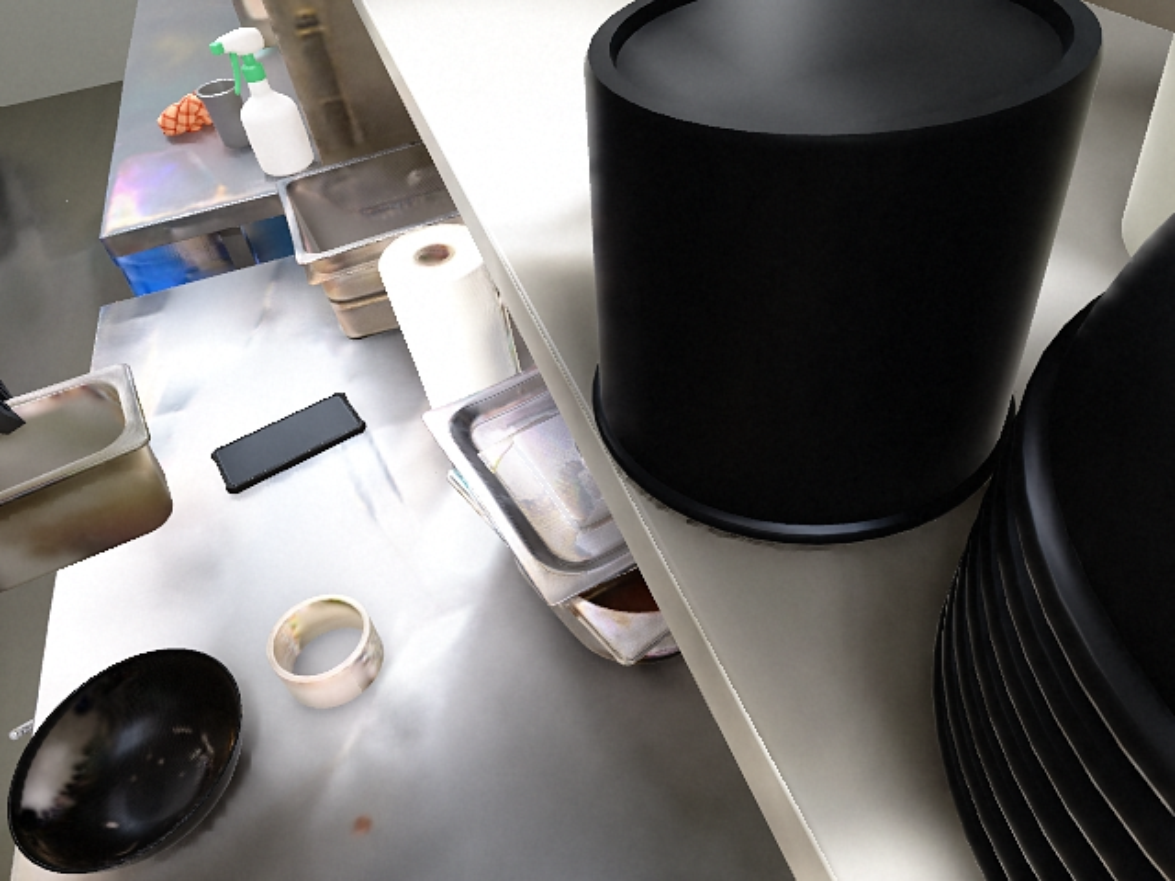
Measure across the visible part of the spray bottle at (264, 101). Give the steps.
True span ≈ 7.3 cm
Edge pixels: (240, 111), (282, 94)
Apparent span = √((282 − 240)² + (111 − 94)²) = 45 px
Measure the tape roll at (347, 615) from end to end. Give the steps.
True span ≈ 10.0 cm
Edge pixels: (300, 602), (350, 701)
Apparent span = √((350 − 300)² + (701 − 602)²) = 111 px
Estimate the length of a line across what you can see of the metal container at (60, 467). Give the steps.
True span ≈ 12.8 cm
Edge pixels: (36, 391), (90, 557)
Apparent span = √((90 − 36)² + (557 − 391)²) = 175 px
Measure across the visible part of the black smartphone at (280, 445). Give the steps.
True span ≈ 16.6 cm
Edge pixels: (220, 474), (355, 411)
Apparent span = √((355 − 220)² + (474 − 411)²) = 149 px
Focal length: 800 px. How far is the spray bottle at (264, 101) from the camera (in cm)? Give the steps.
Distance from the camera = focal length × true span / apparent span = 800 × 7.3 / 45 = 129.8 cm
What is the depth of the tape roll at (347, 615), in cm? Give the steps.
Distance from the camera = focal length × true span / apparent span = 800 × 10.0 / 111 = 72.1 cm
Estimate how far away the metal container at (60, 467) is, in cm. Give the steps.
Distance from the camera = focal length × true span / apparent span = 800 × 12.8 / 175 = 58.5 cm
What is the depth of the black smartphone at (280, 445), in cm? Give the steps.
Distance from the camera = focal length × true span / apparent span = 800 × 16.6 / 149 = 89.1 cm
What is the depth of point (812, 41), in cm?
14.9
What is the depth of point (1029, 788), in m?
0.104
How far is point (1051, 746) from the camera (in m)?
0.098
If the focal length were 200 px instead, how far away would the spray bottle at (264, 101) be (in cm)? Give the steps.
Distance from the camera = focal length × true span / apparent span = 200 × 7.3 / 45 = 32.4 cm
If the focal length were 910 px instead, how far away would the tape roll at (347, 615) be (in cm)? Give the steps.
Distance from the camera = focal length × true span / apparent span = 910 × 10.0 / 111 = 82.0 cm
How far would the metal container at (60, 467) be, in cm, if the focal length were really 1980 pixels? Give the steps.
Distance from the camera = focal length × true span / apparent span = 1980 × 12.8 / 175 = 144.8 cm
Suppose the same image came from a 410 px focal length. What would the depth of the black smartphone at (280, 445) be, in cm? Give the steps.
Distance from the camera = focal length × true span / apparent span = 410 × 16.6 / 149 = 45.7 cm
